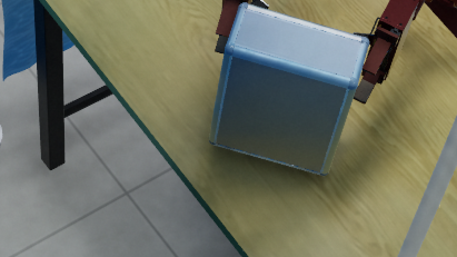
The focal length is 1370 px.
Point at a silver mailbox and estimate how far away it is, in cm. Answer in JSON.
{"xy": [296, 102], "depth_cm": 217.7}
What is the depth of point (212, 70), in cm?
243.9
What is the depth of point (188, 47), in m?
2.453
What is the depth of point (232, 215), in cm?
230.2
